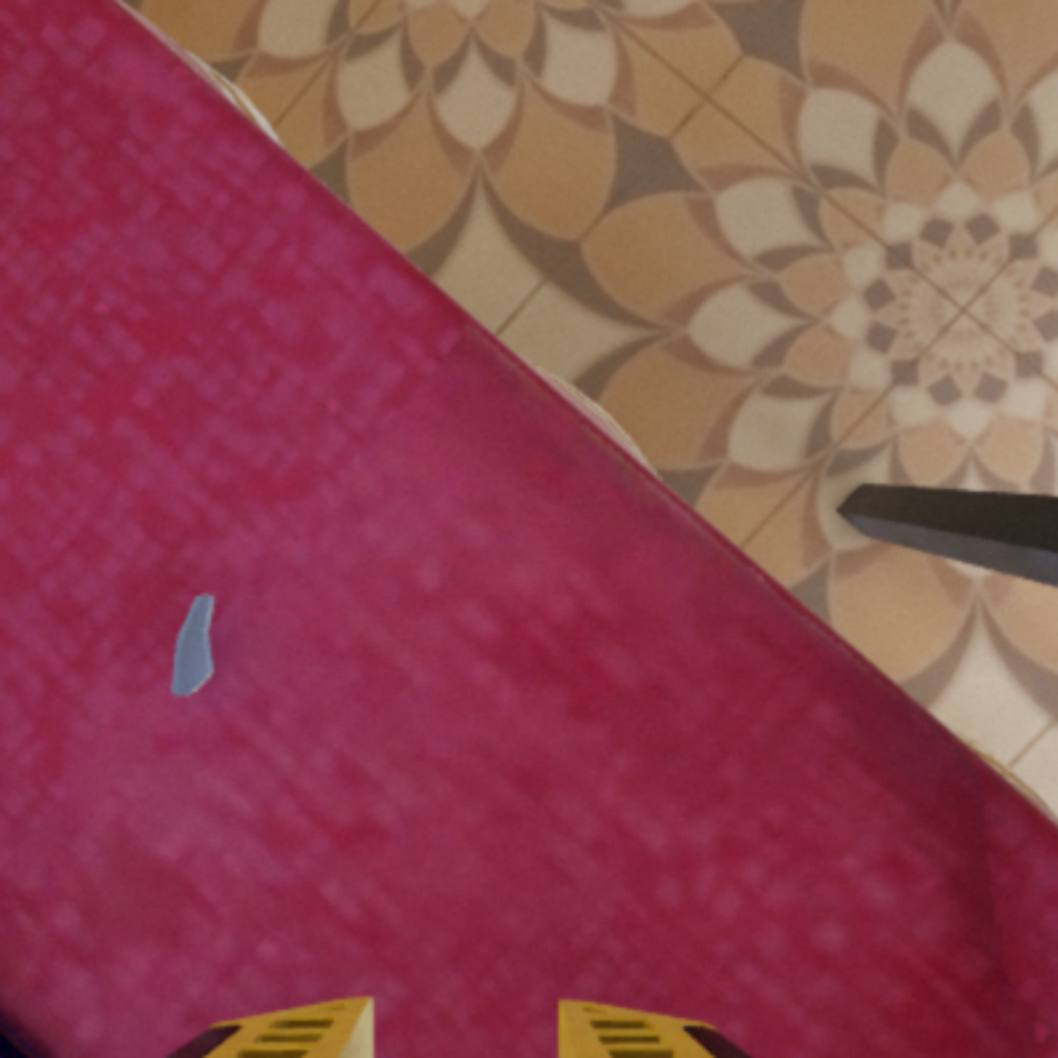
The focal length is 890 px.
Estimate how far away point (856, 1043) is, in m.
0.23
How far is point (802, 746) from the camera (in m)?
0.23
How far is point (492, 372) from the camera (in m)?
0.24
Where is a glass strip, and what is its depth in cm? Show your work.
Pixel: (201, 666)
Edge pixels: (190, 694), (200, 595)
Size in pixels = √((200 − 190)² + (694 − 595)²) = 100 px
True size ≈ 2.7 cm
Depth = focal length × true size / size in pixels = 890 × 2.7 / 100 = 24.0 cm
